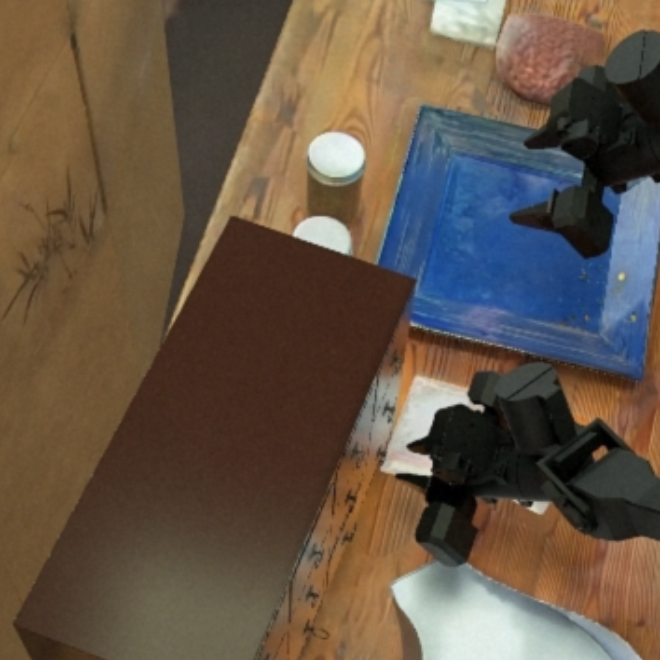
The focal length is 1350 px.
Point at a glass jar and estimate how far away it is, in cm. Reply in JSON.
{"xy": [347, 211], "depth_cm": 152.8}
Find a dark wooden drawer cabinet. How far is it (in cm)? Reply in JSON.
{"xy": [157, 597], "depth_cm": 100.6}
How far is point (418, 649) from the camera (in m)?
1.281
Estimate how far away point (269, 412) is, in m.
1.093
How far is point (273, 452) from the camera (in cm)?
107.5
